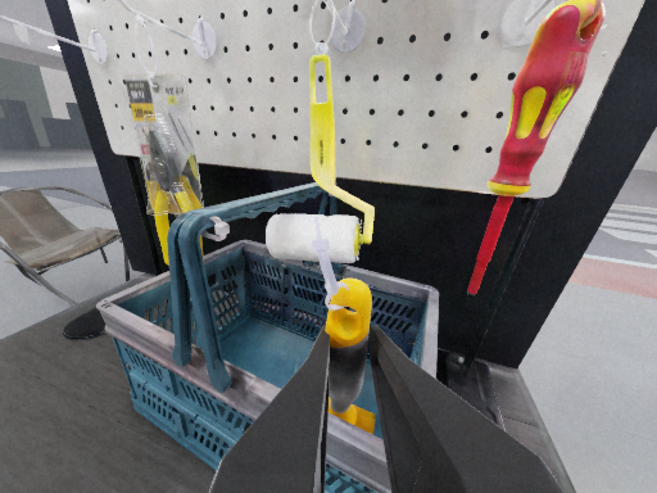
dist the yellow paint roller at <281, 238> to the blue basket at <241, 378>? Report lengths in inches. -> 4.3 inches.
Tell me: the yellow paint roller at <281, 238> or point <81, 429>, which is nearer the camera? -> The yellow paint roller at <281, 238>.
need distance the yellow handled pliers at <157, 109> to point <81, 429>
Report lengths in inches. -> 13.8 inches.
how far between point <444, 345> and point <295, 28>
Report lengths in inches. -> 18.2 inches.
